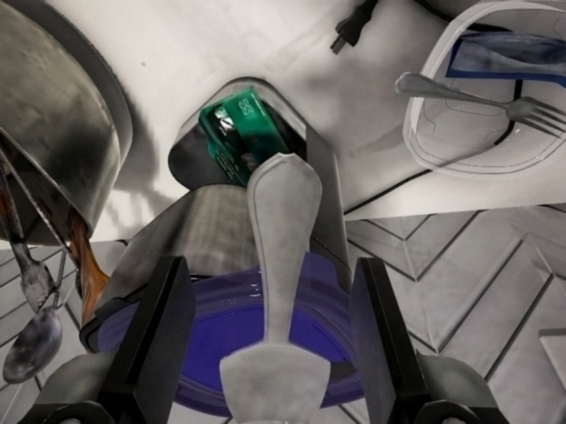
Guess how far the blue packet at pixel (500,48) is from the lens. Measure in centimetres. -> 31.8 cm
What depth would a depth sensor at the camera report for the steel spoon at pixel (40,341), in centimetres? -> 34.9 cm
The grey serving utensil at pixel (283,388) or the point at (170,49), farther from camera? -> the point at (170,49)
